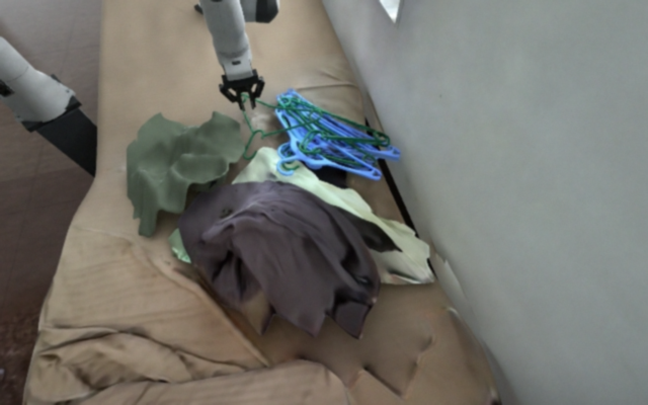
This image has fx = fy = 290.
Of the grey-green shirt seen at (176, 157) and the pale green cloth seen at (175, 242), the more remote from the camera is the grey-green shirt.
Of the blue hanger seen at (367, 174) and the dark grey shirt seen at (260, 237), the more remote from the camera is the blue hanger.
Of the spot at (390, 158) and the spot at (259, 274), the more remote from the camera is the spot at (390, 158).
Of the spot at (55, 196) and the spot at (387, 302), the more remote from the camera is the spot at (55, 196).
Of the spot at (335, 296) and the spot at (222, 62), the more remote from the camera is the spot at (222, 62).
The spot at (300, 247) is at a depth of sixty-four centimetres.
